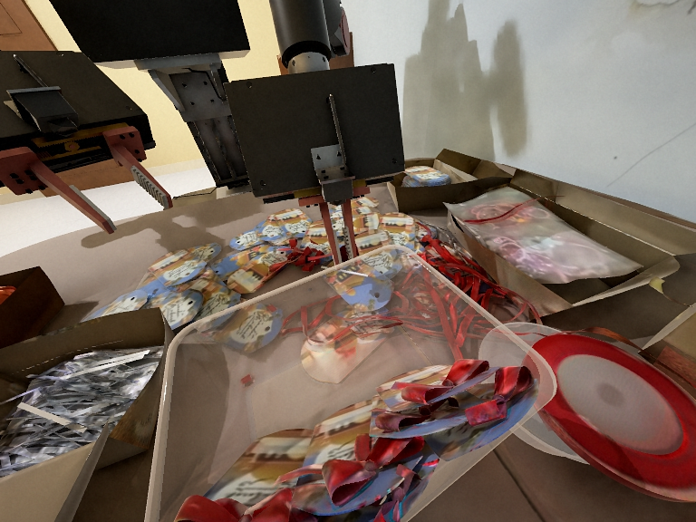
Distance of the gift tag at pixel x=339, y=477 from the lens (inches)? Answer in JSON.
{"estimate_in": 3.4}
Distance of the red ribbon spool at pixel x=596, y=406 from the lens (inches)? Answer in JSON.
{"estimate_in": 5.2}
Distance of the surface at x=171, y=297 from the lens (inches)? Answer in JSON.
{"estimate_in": 11.1}
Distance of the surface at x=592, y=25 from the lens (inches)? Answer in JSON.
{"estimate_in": 14.1}
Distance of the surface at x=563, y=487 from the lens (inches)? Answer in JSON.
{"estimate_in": 5.4}
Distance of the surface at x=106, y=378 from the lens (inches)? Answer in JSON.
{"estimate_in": 8.0}
